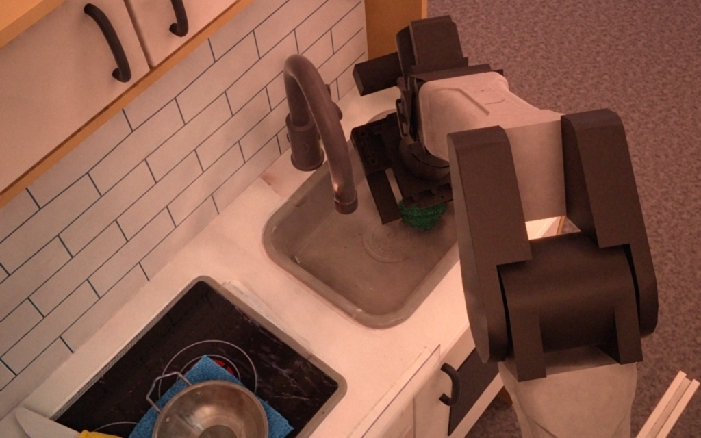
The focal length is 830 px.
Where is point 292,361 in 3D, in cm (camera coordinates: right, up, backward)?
(-5.4, -13.2, -76.7)

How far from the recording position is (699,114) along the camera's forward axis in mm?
1710

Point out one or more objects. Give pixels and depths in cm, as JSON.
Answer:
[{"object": "metal container", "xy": [189, 417], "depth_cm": 72.6}]

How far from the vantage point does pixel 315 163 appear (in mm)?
890

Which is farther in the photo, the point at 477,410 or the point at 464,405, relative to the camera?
the point at 477,410

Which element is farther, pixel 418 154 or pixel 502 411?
pixel 502 411

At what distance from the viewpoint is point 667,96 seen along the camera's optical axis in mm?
1743

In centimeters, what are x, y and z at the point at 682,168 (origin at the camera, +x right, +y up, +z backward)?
(65.9, 10.1, -163.9)

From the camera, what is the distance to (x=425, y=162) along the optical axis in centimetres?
75.3

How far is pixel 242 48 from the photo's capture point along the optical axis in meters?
0.755

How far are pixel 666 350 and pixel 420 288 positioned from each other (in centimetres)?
80.9

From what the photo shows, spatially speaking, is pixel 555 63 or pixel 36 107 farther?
pixel 555 63

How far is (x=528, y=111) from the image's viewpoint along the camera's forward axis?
48.5 cm

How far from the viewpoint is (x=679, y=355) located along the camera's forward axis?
142.3 cm

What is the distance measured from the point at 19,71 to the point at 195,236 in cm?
38.0

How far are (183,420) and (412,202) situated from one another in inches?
11.64

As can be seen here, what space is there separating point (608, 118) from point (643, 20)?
1.577 meters

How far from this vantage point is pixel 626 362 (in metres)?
0.426
